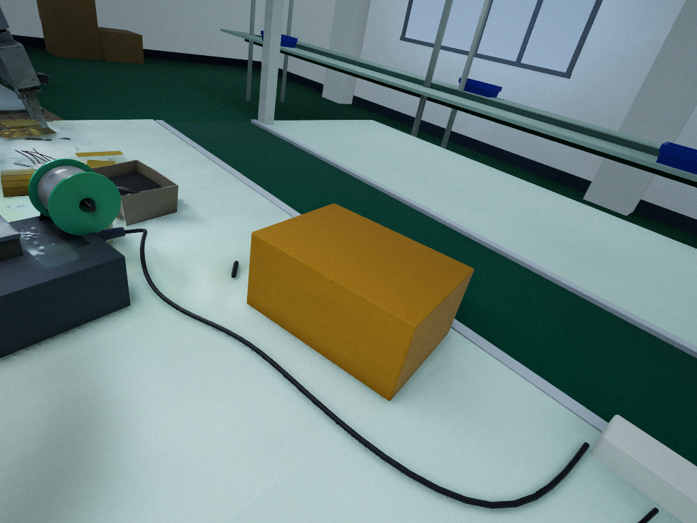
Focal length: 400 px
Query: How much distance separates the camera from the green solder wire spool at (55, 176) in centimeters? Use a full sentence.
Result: From the lens, the green solder wire spool at (55, 176) is about 45.3 cm away.
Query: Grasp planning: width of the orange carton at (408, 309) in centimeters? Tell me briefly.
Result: The orange carton at (408, 309) measures 26.3 cm across.
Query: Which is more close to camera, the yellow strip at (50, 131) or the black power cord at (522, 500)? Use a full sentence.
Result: Of the yellow strip at (50, 131) and the black power cord at (522, 500), the camera is closer to the black power cord.
